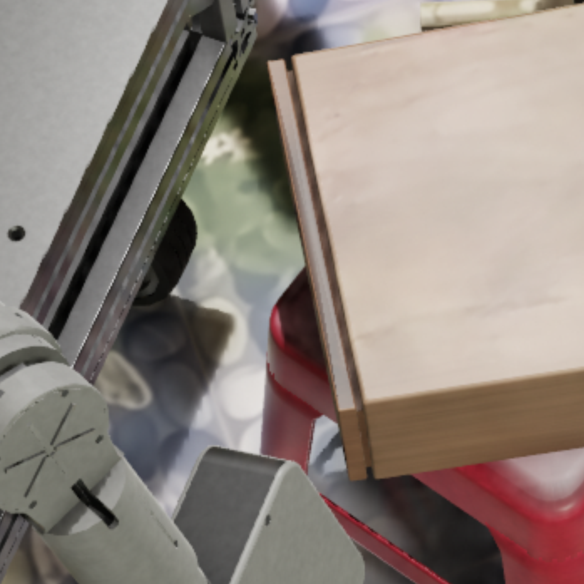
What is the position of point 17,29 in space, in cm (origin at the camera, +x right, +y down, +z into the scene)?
(-15.3, -14.7, 229.8)

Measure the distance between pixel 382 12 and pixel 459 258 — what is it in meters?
0.525

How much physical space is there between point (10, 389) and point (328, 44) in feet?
3.667

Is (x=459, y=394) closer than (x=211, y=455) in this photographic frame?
No

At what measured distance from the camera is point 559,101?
7.569 feet

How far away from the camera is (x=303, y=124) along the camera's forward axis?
232.9cm

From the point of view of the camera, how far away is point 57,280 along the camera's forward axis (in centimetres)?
226.9

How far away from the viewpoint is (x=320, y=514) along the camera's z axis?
1.874 m

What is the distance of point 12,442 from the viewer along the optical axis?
1665 mm

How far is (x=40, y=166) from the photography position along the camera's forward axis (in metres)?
2.257

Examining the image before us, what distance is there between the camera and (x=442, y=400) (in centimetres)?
224.2

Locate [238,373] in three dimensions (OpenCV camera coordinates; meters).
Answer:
(-0.034, 0.053, 2.652)

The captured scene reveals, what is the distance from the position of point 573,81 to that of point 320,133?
0.145 m

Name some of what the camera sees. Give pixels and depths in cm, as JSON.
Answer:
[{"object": "brown wooden box", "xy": [537, 184], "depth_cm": 228.4}, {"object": "red plastic stool", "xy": [576, 494], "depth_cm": 231.1}]

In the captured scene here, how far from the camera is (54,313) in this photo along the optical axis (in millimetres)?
2369

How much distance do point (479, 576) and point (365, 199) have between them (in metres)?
0.375
